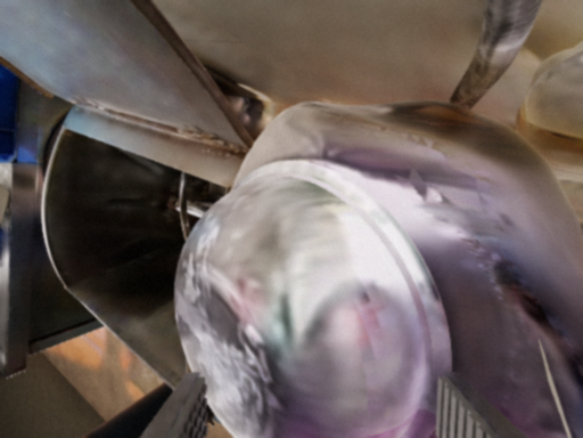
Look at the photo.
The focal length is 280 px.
<question>Tell me how far into the scene point [489, 193] sits, measured from the camera.</question>
<answer>144 millimeters</answer>
<question>Tell me how far into the scene the metal mixing shaft at pixel [175, 204] sits, measured from the camera.</question>
<answer>670 millimeters</answer>
<question>Tell me how far into the scene point [328, 108] sits, measured from the camera.</question>
<answer>168 millimeters</answer>
<question>Tell me how far into the scene point [167, 370] sits, measured from the camera.</question>
<answer>436 millimeters</answer>
<question>Tell me how far into the scene point [347, 220] sits, measured from the camera.</question>
<answer>117 millimeters</answer>
<question>Tell me how far into the scene point [563, 428] sits, measured from the camera.</question>
<answer>118 millimeters</answer>
<question>From the camera, how far is point [73, 38]?</question>
<answer>253 millimeters</answer>
<question>what depth is point [251, 321] at</question>
<answer>109 millimeters</answer>
